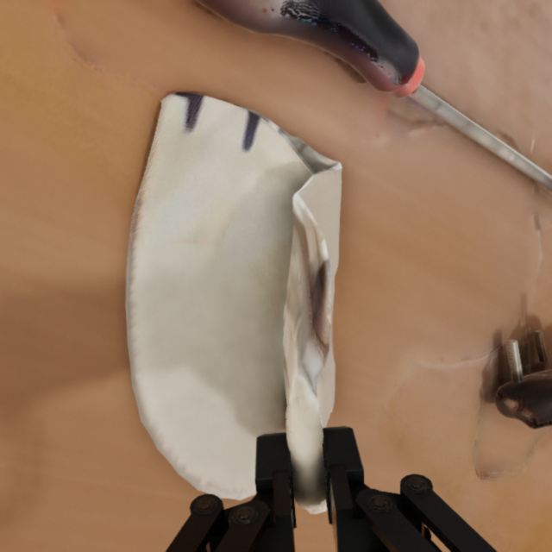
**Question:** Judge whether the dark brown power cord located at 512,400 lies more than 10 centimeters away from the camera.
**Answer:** Yes.

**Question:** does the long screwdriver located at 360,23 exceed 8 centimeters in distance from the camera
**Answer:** Yes.

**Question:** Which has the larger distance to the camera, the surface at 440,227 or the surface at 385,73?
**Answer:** The surface at 440,227.

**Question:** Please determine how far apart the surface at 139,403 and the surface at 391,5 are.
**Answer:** 16.7 centimeters.

